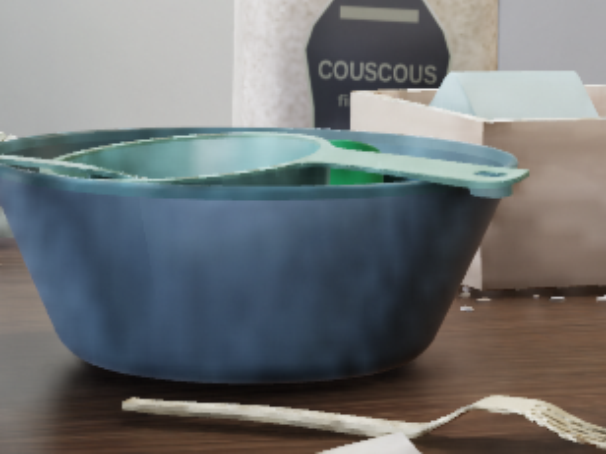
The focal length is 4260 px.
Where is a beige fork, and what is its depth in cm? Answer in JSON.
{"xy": [595, 435], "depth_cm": 124.0}
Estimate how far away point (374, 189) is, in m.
1.311
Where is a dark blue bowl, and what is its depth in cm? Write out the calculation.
Location: (370, 283)
Opposite edges: (27, 270), (459, 283)
Size in the image = √((459 - 27)² + (283 - 270)²) = 432 px
Actual size ≈ 13.7 cm
Distance from the camera = focal length × actual size / size in the image = 4260 × 13.7 / 432 = 135.1 cm
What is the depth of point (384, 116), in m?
1.623
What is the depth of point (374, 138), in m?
1.462
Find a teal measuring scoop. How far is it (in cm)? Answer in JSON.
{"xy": [91, 170], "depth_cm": 132.7}
